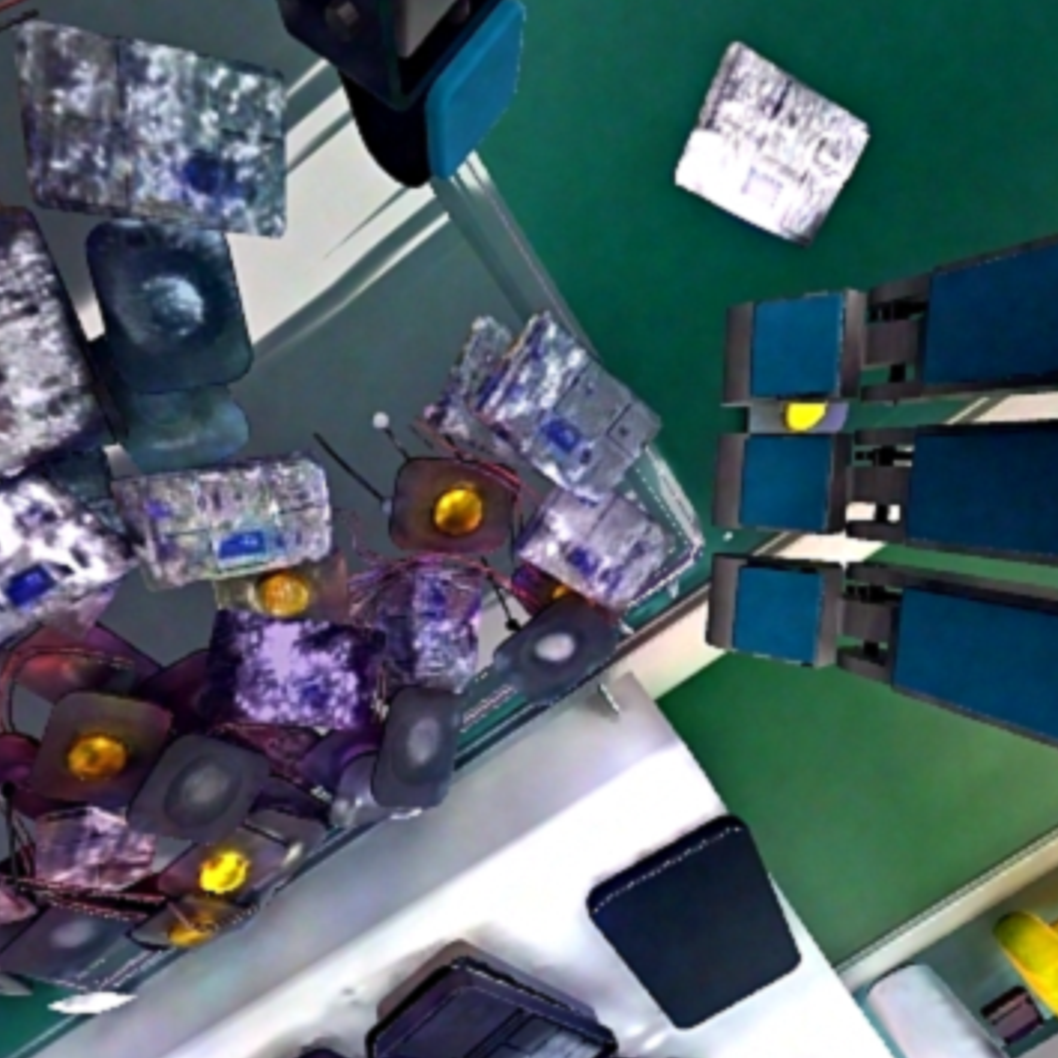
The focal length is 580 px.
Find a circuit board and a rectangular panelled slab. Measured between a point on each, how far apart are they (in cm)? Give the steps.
Circuit board: pixel (566, 407), depth ≈ 20.4 cm
Rectangular panelled slab: pixel (243, 527), depth ≈ 19.8 cm
Gap across the image ≈ 11.9 cm
Depth gap = 20.4 - 19.8 = 0.6 cm
Total distance = sqrt(gap across the image^2 + depth gap^2) = sqrt(11.9^2 + 0.6^2) = 11.9 cm
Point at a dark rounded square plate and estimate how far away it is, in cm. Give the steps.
Position in the image: (162, 312)
Edges: (150, 221), (189, 391)
Apparent size = sqrt((189 - 150)^2 + (391 - 221)^2) = 174 px
Real size ≈ 4.8 cm
Depth = focal length * real size / apparent size = 580 * 4.8 / 174 = 16.0 cm
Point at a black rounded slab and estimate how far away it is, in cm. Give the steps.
Position in the image: (718, 889)
Edges: (627, 966), (770, 885)
Apparent size = sqrt((770 - 627)^2 + (966 - 885)^2) = 164 px
Real size ≈ 8.1 cm
Depth = focal length * real size / apparent size = 580 * 8.1 / 164 = 28.6 cm
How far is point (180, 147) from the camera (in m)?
0.158
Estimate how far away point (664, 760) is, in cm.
24.2
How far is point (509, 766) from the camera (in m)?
0.275
